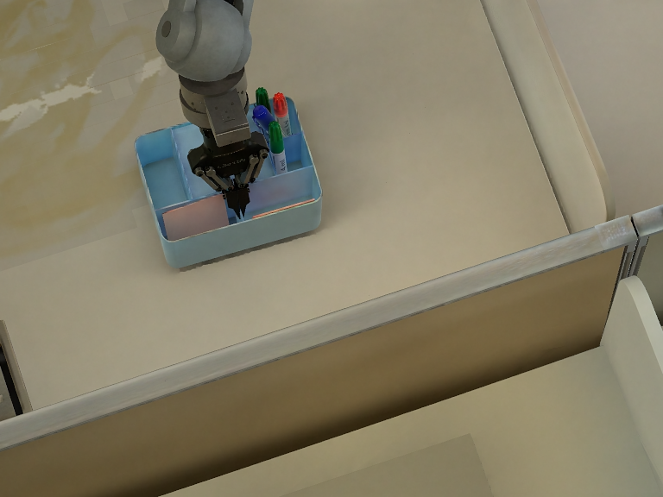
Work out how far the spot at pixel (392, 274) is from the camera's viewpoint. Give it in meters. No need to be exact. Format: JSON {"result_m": 3.6}
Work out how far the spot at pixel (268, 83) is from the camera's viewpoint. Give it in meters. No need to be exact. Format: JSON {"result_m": 3.7}
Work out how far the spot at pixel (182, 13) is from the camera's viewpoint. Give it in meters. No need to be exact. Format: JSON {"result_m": 3.2}
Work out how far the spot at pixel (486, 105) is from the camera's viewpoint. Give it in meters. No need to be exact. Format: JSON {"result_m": 3.7}
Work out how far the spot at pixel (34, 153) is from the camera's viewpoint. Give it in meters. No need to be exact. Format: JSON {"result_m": 3.7}
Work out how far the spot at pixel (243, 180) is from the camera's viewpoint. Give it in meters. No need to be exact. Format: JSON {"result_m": 3.5}
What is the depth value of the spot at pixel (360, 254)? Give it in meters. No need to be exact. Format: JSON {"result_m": 3.6}
